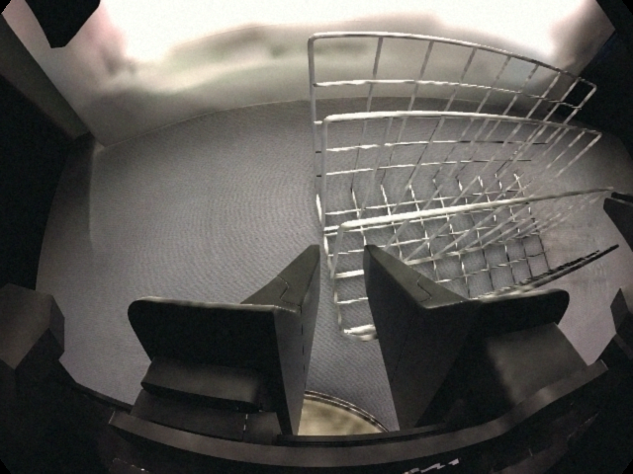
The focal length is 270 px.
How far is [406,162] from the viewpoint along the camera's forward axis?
0.250m

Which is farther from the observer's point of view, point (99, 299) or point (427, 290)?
point (99, 299)

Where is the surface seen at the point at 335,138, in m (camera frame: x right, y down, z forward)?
(0.020, -0.100, 0.259)

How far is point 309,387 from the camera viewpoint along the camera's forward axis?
18.4cm

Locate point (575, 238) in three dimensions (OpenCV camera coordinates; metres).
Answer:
(0.324, 0.002, 0.222)

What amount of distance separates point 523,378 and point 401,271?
0.052 metres

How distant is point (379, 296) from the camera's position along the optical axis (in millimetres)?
88

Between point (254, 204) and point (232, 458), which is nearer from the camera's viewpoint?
point (232, 458)

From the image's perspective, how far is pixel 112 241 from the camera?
223mm

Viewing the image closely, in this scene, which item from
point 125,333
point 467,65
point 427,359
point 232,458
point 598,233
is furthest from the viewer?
point 598,233

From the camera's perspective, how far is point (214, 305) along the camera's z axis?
0.038 metres

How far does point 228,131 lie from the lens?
26.5 centimetres

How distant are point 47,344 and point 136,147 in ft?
1.058

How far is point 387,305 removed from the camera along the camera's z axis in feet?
0.264

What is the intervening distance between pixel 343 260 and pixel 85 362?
0.939ft

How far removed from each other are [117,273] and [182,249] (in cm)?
8.1

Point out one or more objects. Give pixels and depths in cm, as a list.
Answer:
- wire dish rack [542, 277]: 13.5 cm

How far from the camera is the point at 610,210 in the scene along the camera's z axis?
118 millimetres
